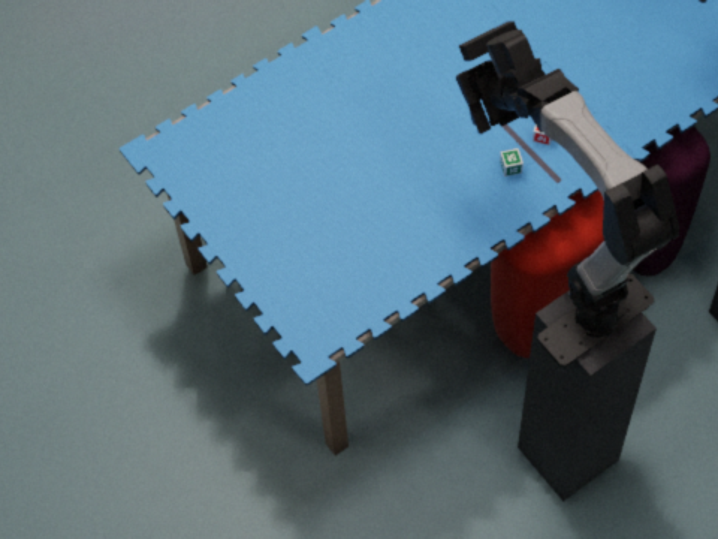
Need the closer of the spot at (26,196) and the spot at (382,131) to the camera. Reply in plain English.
Weighing the spot at (26,196) against the spot at (382,131) for camera distance, the nearer is the spot at (382,131).
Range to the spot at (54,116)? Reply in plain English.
The camera's distance to the spot at (54,116) comes out to 3.54 metres.
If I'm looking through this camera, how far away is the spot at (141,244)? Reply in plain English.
From the lens, the spot at (141,244) is about 3.38 metres away.
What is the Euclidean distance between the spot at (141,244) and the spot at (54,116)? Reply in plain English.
Measured in 3D, the distance from the spot at (141,244) to the spot at (54,116) is 0.39 metres.
